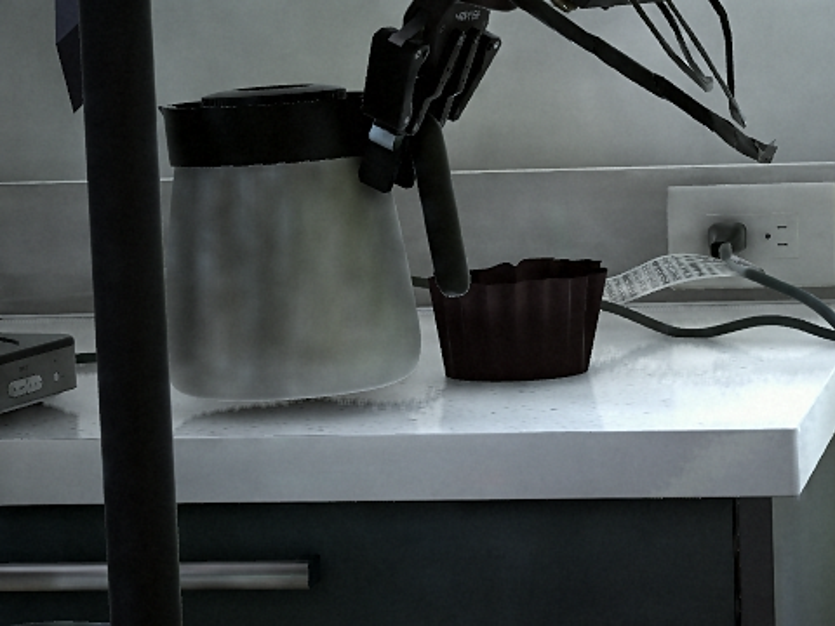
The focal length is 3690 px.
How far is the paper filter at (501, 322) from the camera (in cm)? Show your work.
True size ≈ 10.3 cm
Edge pixels: (437, 329), (599, 313)
Size in pixels = √((599 - 437)² + (329 - 313)²) = 163 px
Distance = focal length × true size / size in pixels = 3690 × 10.3 / 163 = 233.2 cm
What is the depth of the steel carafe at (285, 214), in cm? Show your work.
True size ≈ 17.2 cm
Edge pixels: (278, 104), (298, 397)
Size in pixels = √((298 - 278)² + (397 - 104)²) = 294 px
Distance = focal length × true size / size in pixels = 3690 × 17.2 / 294 = 215.9 cm
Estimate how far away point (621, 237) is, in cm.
269.9
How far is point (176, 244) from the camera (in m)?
2.195
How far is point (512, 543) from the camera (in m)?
2.104
